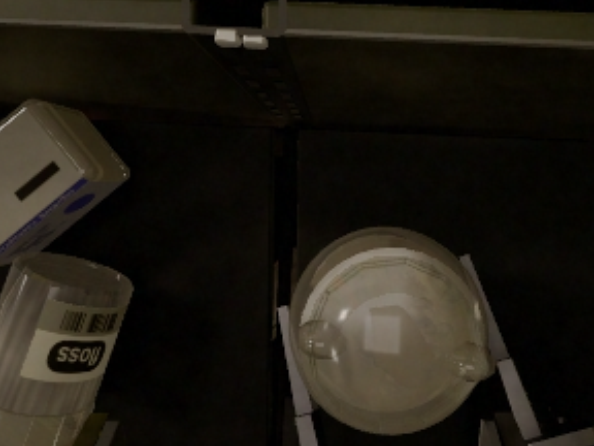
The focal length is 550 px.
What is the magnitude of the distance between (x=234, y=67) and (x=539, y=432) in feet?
0.58

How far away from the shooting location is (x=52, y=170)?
26.8 cm

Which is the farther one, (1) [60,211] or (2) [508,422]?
(1) [60,211]

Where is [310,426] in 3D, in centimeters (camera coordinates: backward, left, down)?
(-22.3, -0.6, 7.9)

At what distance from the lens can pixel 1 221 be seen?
0.27 m

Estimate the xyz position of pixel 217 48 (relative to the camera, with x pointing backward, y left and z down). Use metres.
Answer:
(-0.147, 0.021, -0.048)

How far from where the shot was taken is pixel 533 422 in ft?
0.69

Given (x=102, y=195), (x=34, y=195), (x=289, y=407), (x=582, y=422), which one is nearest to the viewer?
(x=582, y=422)

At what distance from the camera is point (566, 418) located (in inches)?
8.75

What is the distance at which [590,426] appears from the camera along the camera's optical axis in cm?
20.3

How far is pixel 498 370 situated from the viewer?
0.710ft

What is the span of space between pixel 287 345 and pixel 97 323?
0.346 feet

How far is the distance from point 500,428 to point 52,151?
23.2 centimetres

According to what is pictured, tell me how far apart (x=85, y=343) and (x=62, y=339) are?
1.1 centimetres

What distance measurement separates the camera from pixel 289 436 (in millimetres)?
1480

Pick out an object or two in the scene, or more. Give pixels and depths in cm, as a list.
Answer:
- clear round tub [44, 368]: 27.3 cm

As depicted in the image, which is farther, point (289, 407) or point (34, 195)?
point (289, 407)

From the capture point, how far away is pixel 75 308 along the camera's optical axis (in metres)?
0.27
